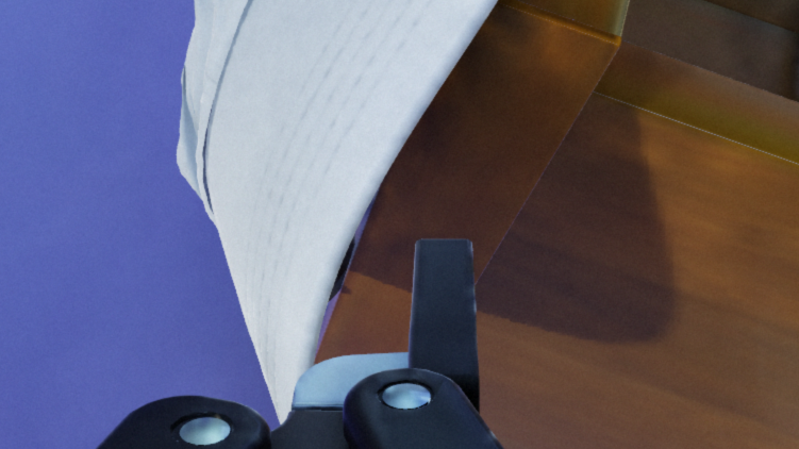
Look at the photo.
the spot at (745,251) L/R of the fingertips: right
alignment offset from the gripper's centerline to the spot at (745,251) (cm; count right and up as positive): (3.9, -4.2)
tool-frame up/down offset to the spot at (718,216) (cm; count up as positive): -3.1
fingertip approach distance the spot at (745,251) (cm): 11.1
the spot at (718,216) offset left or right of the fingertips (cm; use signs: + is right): 3.1
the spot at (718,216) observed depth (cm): 27.9
